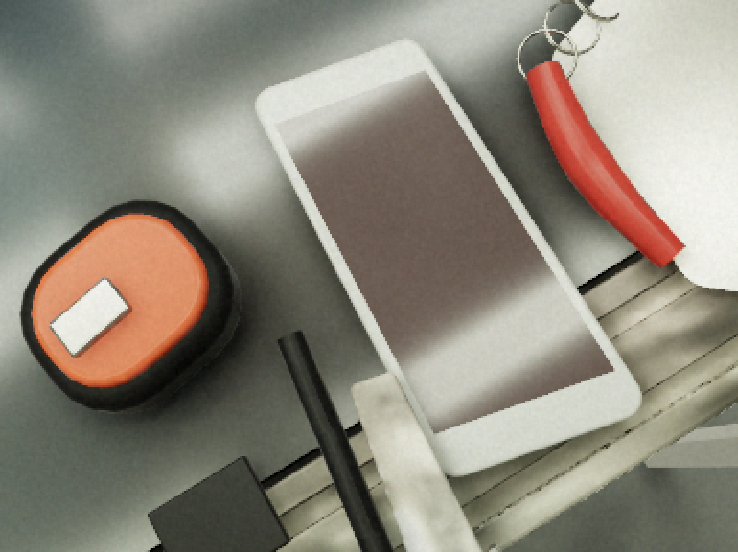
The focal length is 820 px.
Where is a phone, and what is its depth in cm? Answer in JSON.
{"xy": [430, 238], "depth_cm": 30.2}
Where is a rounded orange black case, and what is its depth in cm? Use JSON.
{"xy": [156, 280], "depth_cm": 28.4}
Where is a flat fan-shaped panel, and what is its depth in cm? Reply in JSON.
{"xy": [687, 133], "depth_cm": 30.6}
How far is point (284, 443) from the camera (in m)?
0.296
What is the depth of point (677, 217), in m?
0.298
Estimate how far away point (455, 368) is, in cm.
28.9
